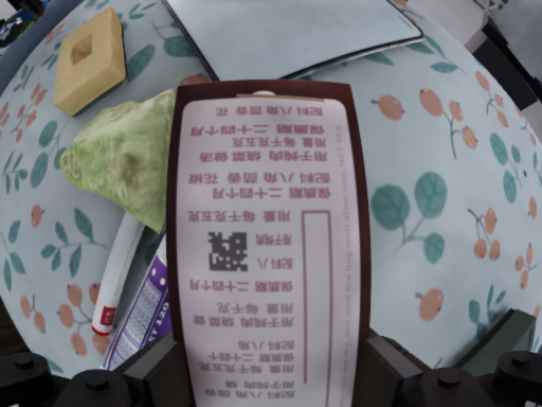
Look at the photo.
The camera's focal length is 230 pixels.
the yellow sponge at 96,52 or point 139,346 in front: point 139,346
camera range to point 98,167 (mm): 106
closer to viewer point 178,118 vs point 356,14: point 178,118
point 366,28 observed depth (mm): 163
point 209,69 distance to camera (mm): 152
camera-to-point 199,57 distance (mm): 154
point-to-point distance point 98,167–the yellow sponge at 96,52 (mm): 119
